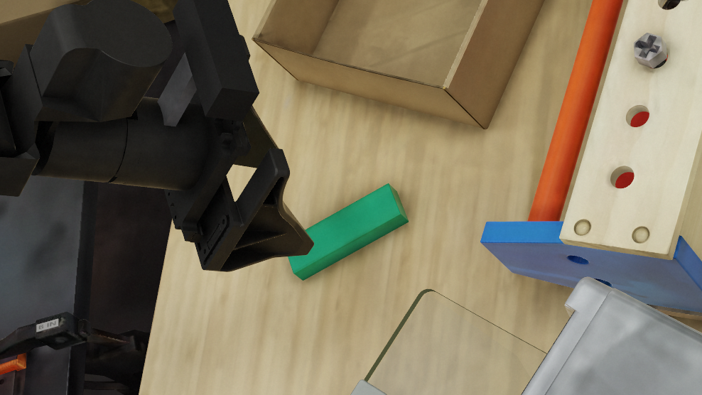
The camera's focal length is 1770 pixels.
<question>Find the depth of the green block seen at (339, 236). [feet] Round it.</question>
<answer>4</answer>
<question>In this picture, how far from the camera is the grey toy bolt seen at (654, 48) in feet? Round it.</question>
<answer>4</answer>
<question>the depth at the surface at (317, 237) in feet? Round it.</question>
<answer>4</answer>
